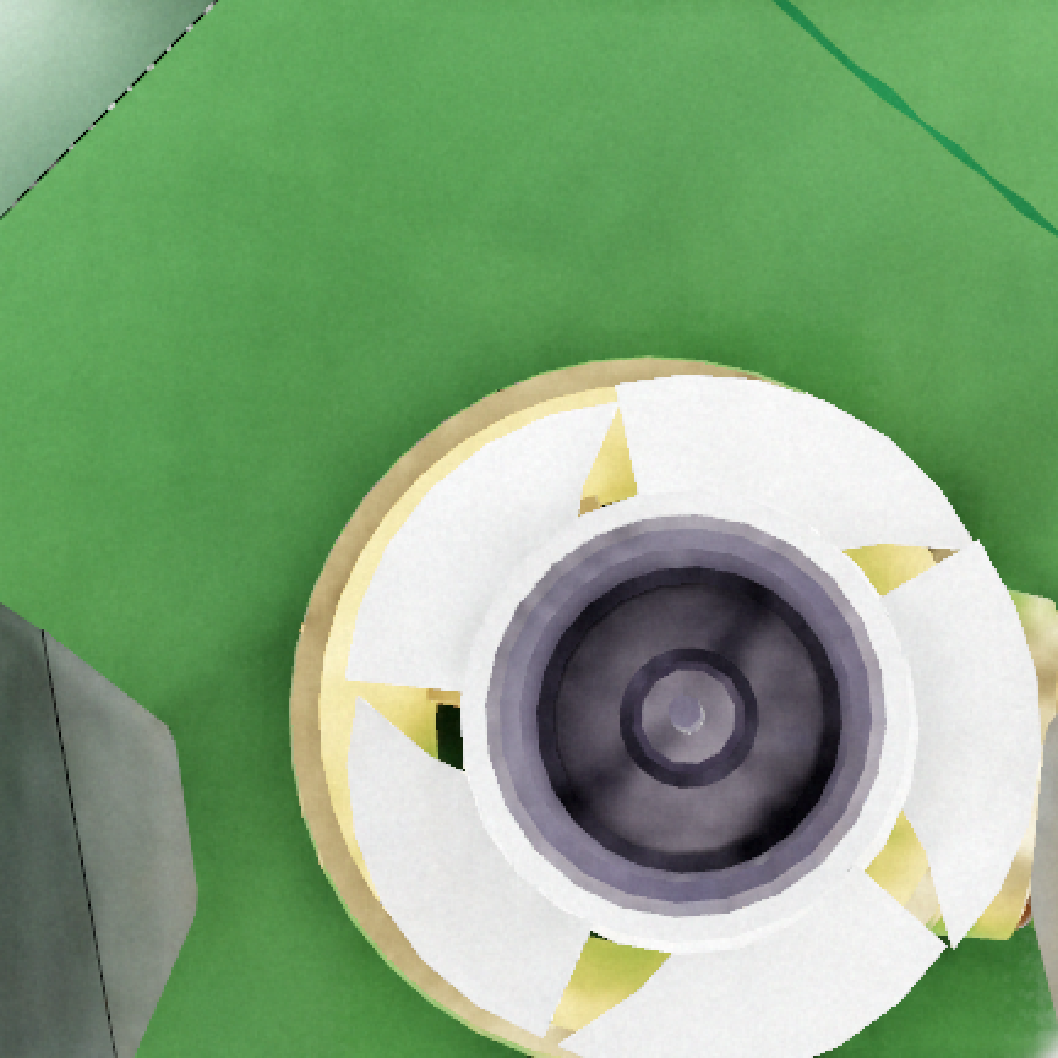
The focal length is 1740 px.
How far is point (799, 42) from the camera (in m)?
0.14
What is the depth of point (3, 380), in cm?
14.1
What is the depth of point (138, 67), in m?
0.14
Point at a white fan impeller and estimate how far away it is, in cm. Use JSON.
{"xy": [686, 814], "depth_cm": 10.3}
